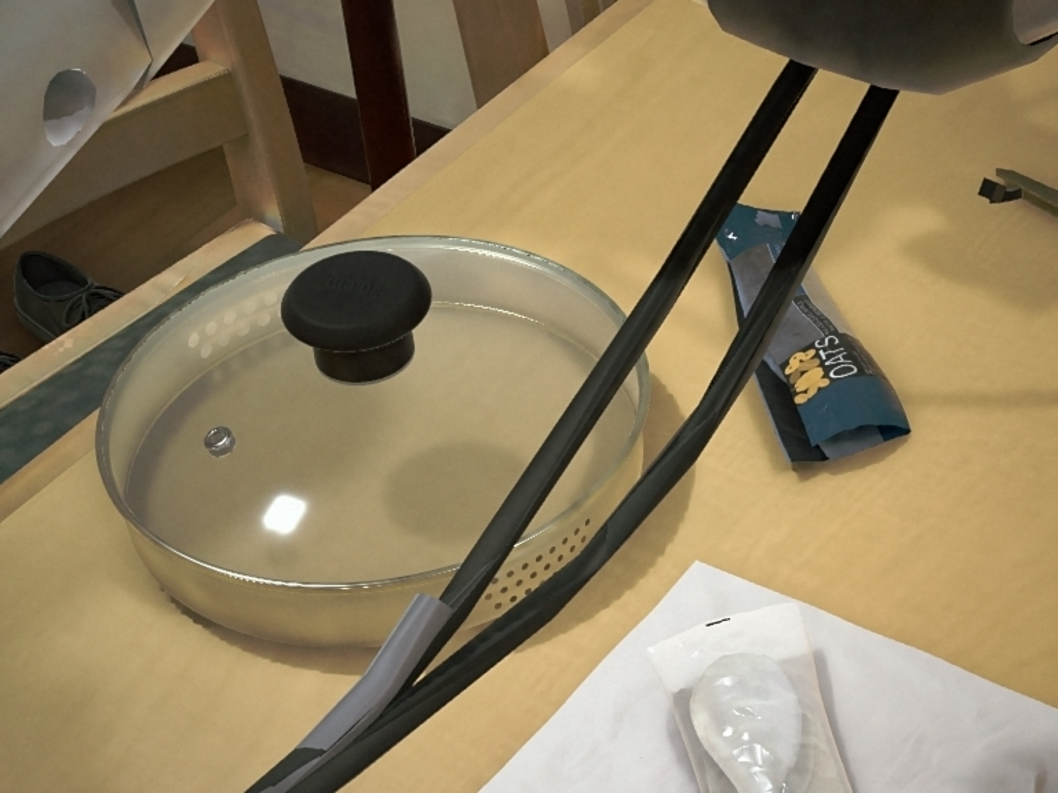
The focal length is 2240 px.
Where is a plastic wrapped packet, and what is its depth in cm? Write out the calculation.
Position in the image: (737, 722)
Edge pixels: (682, 734), (821, 695)
Span in the image = √((821 - 682)² + (734 - 695)²) = 144 px
Real span ≈ 4.6 cm
Distance from the camera = focal length × real span / span in the image = 2240 × 4.6 / 144 = 71.6 cm
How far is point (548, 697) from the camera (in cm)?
75.0
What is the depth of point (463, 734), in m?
0.740
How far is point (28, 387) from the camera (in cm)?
144.4
